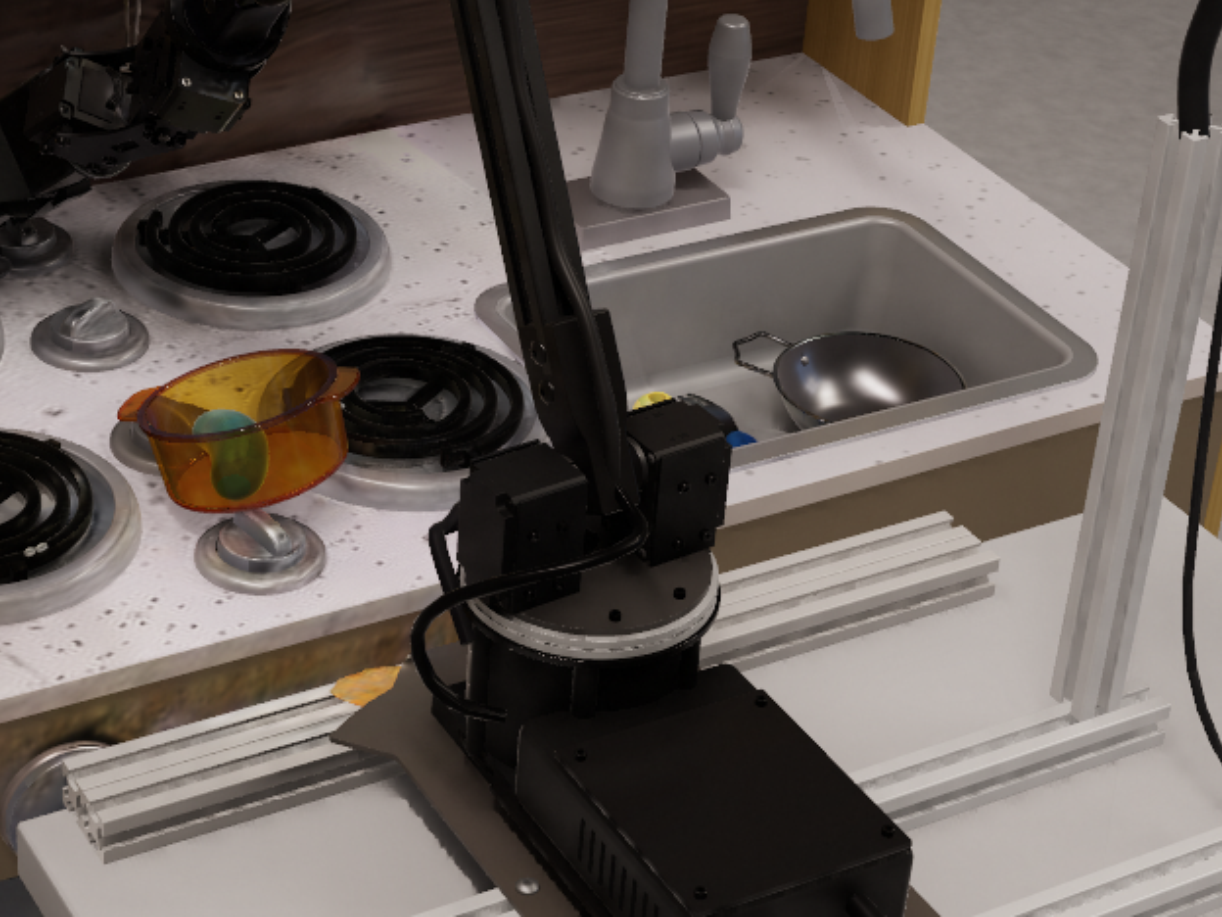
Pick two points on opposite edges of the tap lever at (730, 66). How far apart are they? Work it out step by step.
Actual span: about 5.6 cm
Opposite edges: (730, 14), (730, 119)
Span in pixels = 119 - 14 = 105 px
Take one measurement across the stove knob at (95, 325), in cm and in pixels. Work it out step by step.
Actual span: about 3.7 cm
Opposite edges: (53, 341), (125, 315)
Span in pixels = sqrt((125 - 53)^2 + (341 - 315)^2) = 77 px
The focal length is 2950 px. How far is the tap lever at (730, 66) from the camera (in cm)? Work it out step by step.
Depth = focal length * actual span / span in pixels = 2950 * 5.6 / 105 = 157.3 cm
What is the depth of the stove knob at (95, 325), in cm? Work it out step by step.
Depth = focal length * actual span / span in pixels = 2950 * 3.7 / 77 = 141.8 cm
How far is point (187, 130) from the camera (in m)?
1.259
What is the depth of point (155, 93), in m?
1.205
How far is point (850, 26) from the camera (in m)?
1.653
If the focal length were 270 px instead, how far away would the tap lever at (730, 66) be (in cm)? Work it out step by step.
Depth = focal length * actual span / span in pixels = 270 * 5.6 / 105 = 14.4 cm
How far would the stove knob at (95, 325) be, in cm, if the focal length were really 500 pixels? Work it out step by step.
Depth = focal length * actual span / span in pixels = 500 * 3.7 / 77 = 24.0 cm
